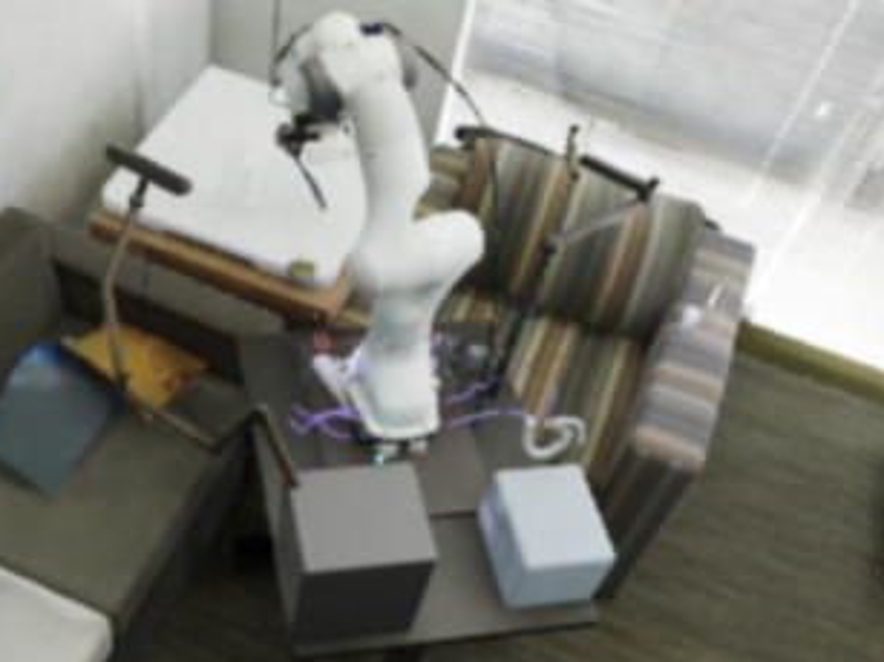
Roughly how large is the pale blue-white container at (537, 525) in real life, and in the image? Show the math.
Real size ≈ 24.0 cm
Edge pixels: (525, 469), (566, 601)
Size in pixels = √((566 − 525)² + (601 − 469)²) = 138 px
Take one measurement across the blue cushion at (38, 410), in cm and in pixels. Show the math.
Real size ≈ 23.1 cm
Edge pixels: (3, 385), (89, 446)
Size in pixels = √((89 − 3)² + (446 − 385)²) = 105 px
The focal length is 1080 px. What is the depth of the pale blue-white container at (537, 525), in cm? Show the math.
Distance = focal length × real size / size in pixels = 1080 × 24.0 / 138 = 187.8 cm
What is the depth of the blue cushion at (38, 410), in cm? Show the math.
Distance = focal length × real size / size in pixels = 1080 × 23.1 / 105 = 237.6 cm
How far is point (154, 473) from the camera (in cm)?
235.4
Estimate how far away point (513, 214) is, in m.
2.668
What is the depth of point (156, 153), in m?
2.657
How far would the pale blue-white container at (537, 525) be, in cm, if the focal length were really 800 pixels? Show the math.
Distance = focal length × real size / size in pixels = 800 × 24.0 / 138 = 139.1 cm
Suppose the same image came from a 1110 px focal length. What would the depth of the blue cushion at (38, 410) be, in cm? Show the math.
Distance = focal length × real size / size in pixels = 1110 × 23.1 / 105 = 244.2 cm
